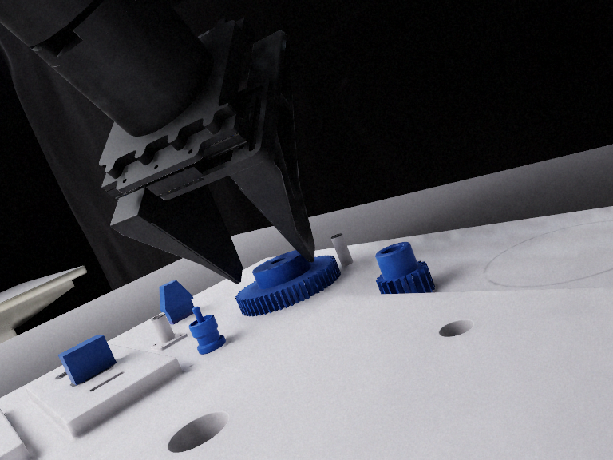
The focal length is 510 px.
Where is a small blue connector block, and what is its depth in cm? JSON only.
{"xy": [172, 305], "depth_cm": 33.9}
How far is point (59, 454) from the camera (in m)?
0.196
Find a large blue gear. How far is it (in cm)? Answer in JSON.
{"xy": [281, 283], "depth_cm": 28.4}
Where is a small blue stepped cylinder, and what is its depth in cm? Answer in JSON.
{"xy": [206, 324], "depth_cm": 24.6}
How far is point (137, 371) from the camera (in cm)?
23.3
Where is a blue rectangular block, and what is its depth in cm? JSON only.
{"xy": [88, 365], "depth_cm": 25.4}
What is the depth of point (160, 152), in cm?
23.5
